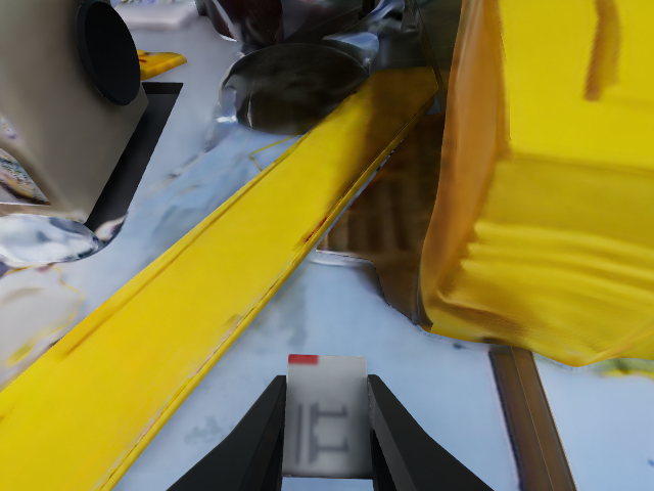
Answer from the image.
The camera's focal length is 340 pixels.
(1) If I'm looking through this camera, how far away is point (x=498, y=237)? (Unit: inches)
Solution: around 3.9 in
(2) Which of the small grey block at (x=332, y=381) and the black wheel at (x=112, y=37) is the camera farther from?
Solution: the black wheel
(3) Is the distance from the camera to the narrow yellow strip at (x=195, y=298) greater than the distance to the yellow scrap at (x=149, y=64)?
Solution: no
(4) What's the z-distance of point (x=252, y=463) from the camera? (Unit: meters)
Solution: around 0.061 m
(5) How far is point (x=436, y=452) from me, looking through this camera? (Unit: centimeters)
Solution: around 6.3 cm
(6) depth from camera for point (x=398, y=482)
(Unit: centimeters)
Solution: around 6.5 cm
